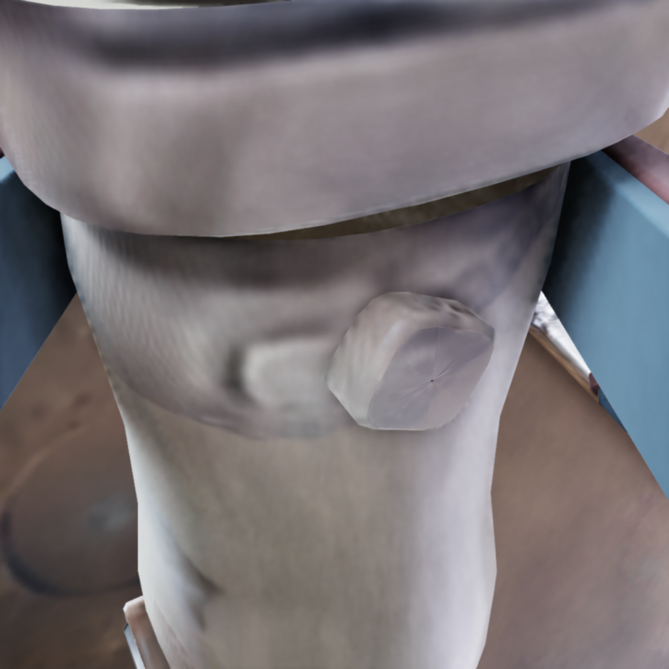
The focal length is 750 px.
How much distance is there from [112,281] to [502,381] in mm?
46

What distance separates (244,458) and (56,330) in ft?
0.765

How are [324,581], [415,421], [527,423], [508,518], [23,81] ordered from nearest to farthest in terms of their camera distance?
[23,81], [415,421], [324,581], [527,423], [508,518]

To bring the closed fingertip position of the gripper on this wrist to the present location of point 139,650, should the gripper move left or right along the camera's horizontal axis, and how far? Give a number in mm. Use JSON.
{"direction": "left", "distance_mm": 28}

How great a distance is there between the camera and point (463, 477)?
0.315ft

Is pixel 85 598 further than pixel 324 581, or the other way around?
pixel 85 598

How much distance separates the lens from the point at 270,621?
0.329ft

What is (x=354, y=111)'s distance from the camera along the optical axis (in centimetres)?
5.2

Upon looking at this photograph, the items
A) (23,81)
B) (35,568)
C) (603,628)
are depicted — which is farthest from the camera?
(603,628)

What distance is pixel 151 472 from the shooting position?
0.315 feet

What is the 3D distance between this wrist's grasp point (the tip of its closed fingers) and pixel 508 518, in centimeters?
44.3

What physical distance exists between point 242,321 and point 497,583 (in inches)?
20.30

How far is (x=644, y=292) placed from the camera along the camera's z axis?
0.066 m

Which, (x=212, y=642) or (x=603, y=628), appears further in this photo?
(x=603, y=628)

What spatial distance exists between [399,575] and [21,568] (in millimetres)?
282

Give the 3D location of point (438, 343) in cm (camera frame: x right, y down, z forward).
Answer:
(0.9, 0.1, 6.8)

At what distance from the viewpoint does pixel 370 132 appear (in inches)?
2.11

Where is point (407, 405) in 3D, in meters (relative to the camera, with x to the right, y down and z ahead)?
(0.007, 0.007, 0.070)

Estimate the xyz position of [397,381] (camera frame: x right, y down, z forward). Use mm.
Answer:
(6, 4, 68)

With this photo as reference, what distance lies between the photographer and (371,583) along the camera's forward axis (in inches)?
3.81

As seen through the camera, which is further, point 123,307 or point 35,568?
point 35,568

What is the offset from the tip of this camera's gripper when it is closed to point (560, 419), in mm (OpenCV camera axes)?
(151, 79, 383)

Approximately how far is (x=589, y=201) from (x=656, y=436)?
0.027 m

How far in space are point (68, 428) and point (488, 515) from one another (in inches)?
9.36

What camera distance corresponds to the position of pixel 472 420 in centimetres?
8.8

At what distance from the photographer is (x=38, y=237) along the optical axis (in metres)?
0.083

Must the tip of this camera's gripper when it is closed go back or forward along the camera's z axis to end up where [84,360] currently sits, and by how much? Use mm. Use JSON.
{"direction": "forward", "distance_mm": 196}
